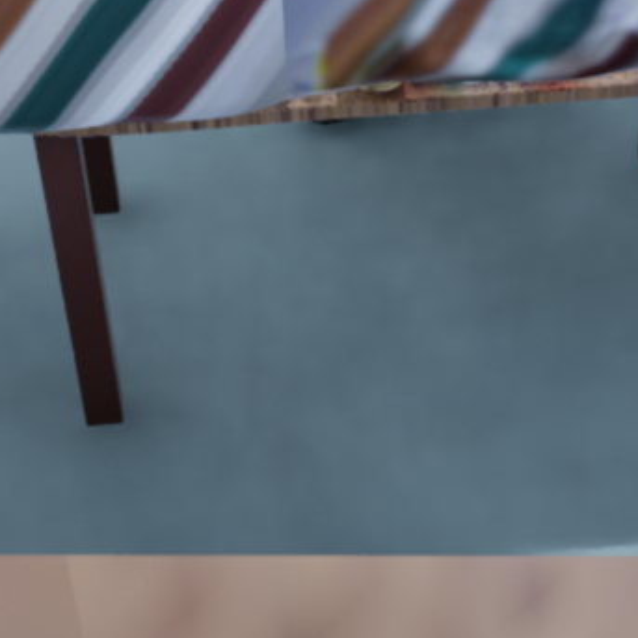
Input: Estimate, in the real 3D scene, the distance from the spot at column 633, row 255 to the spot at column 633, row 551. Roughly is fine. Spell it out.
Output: sixty-six centimetres
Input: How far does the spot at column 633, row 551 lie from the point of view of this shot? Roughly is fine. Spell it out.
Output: two hundred eighty-four centimetres
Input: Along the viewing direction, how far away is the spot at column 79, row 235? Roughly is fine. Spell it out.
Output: two hundred seventy-five centimetres
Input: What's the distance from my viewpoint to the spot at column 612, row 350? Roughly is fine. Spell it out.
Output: three hundred thirteen centimetres
